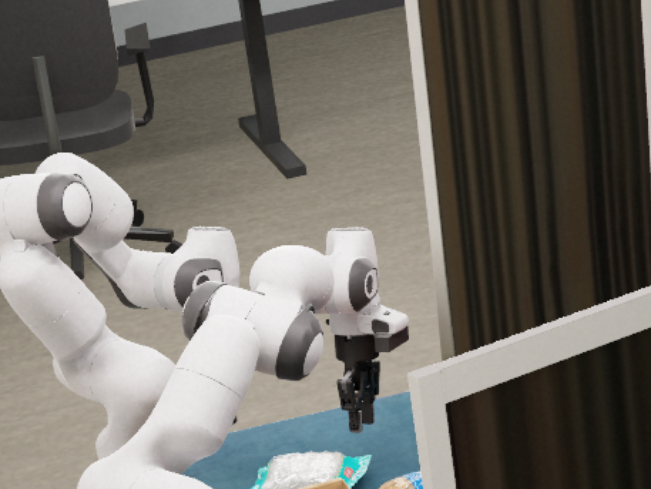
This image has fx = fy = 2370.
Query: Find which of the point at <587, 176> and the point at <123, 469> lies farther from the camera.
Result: The point at <587, 176>.
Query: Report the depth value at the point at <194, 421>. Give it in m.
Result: 3.37 metres.
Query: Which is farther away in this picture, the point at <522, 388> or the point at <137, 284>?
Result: The point at <137, 284>.
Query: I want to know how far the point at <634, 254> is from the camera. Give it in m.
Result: 4.53 metres.
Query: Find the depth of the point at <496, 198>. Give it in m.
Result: 4.60 metres.
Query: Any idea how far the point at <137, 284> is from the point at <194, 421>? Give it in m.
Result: 0.67 metres.
